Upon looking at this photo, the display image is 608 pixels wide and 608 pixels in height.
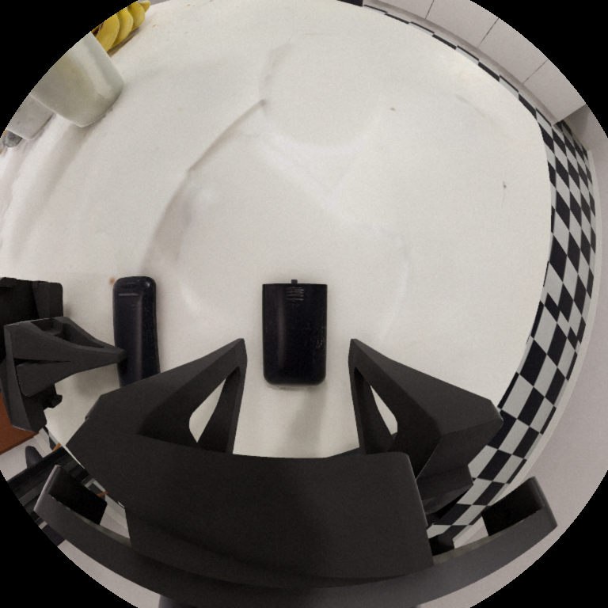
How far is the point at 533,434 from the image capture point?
90.9 cm

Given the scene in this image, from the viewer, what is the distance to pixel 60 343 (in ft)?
0.28

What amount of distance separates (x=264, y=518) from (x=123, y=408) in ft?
0.12

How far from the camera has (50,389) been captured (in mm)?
108

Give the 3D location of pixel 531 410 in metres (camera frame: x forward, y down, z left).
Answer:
(0.903, 0.670, -1.433)

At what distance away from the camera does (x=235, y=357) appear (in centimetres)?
9.6

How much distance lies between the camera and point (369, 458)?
32 millimetres

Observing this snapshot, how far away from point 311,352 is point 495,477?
187.7cm

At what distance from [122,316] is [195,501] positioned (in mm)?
145

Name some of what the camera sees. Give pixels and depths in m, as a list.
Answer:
- black battery cover (284, 326): 0.127 m

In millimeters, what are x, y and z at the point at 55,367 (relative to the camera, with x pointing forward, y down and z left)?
(81, 37, 145)

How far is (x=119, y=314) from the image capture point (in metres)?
0.13

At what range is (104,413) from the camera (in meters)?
0.04

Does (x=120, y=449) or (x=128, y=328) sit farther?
(x=128, y=328)

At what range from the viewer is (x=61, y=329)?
0.11 m

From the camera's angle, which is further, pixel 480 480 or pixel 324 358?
pixel 480 480

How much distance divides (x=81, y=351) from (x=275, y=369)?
119 mm

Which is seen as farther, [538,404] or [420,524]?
[538,404]
